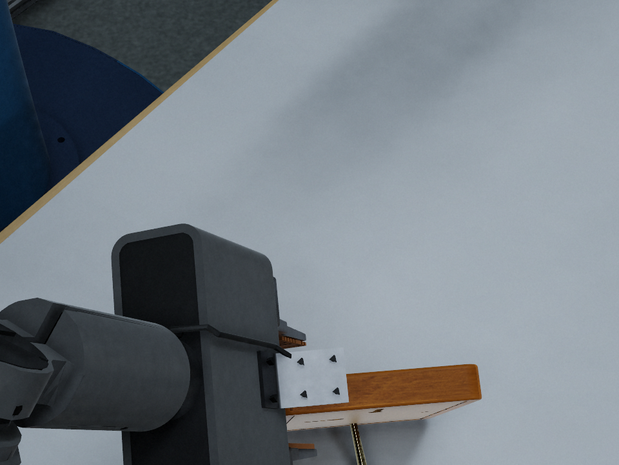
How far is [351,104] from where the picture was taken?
104.0cm

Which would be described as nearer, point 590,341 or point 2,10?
point 590,341

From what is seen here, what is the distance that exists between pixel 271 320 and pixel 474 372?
0.518ft

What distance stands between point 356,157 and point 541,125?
17.0 centimetres

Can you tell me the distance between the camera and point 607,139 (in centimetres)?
102.7

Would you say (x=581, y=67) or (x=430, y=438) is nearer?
(x=430, y=438)

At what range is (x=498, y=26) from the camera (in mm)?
1113

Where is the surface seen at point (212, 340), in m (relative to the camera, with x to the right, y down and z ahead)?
(-0.043, 0.048, 0.515)

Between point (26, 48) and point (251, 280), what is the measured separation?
3.406 ft

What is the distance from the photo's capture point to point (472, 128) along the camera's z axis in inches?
40.49

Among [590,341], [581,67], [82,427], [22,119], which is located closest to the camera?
[82,427]

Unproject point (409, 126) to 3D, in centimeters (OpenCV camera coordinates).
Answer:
(8.8, -9.3, 102.6)

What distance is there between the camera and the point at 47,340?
1.438 ft

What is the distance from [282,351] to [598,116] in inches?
22.36

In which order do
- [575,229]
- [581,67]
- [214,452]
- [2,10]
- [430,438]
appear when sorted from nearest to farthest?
[214,452], [430,438], [575,229], [581,67], [2,10]

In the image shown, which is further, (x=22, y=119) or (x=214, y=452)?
(x=22, y=119)

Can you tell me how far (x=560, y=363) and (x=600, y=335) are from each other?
4.3cm

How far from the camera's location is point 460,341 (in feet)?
2.918

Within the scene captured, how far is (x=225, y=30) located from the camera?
1961mm

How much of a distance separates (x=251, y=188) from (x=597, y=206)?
0.290 m

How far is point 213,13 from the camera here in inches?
78.14

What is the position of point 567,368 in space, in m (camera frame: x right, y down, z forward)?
(0.194, 0.102, 0.878)

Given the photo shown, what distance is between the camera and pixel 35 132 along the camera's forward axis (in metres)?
1.298
